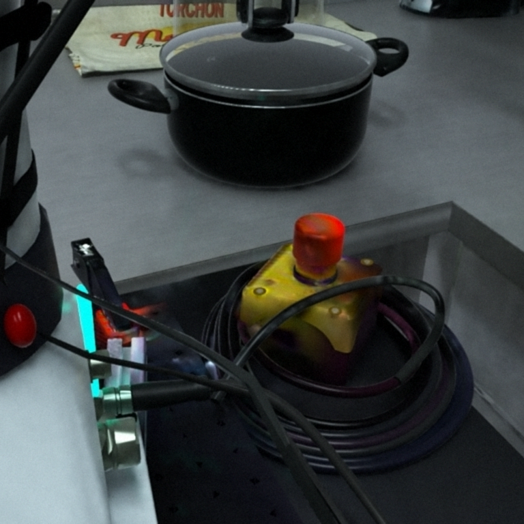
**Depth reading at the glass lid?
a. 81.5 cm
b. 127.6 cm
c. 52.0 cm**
a

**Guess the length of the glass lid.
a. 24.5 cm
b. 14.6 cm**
a

